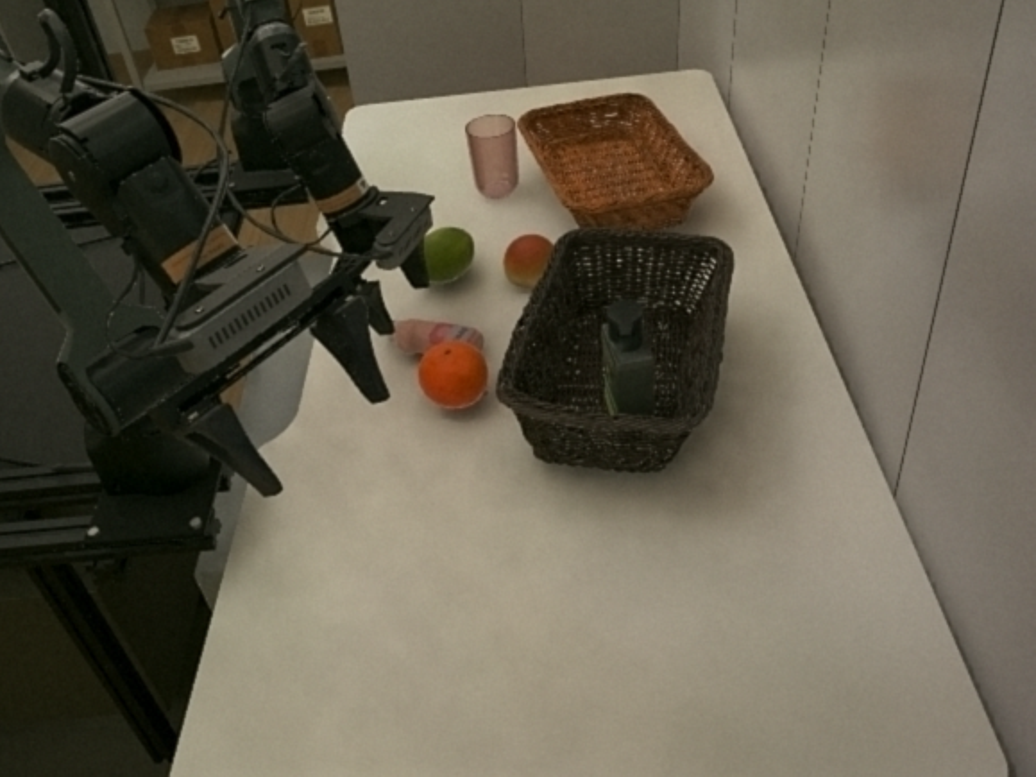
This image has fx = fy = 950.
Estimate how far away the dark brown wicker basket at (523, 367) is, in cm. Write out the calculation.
Physical span ~ 19.7 cm
Opposite edges: (511, 332), (720, 363)
Apparent span = sqrt((720 - 511)**2 + (363 - 332)**2) = 211 px
Depth = focal length * physical span / apparent span = 950 * 19.7 / 211 = 88.7 cm
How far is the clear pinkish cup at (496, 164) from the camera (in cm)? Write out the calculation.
Physical span ~ 11.6 cm
Opposite edges: (488, 114), (502, 198)
Apparent span = sqrt((502 - 488)**2 + (198 - 114)**2) = 85 px
Depth = focal length * physical span / apparent span = 950 * 11.6 / 85 = 129.6 cm
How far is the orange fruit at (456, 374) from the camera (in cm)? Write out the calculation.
Physical span ~ 7.4 cm
Opposite edges: (416, 374), (488, 374)
Apparent span = 488 - 416 = 72 px
Depth = focal length * physical span / apparent span = 950 * 7.4 / 72 = 97.6 cm
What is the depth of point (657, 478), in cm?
89.5
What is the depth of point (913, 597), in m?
0.765
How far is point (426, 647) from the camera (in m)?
0.786
